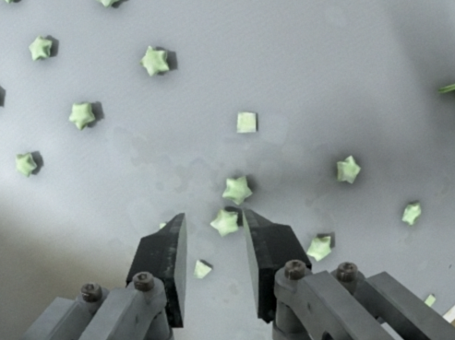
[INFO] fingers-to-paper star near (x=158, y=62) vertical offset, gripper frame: 0.072 metres up
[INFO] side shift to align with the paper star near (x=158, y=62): 0.028 metres to the left
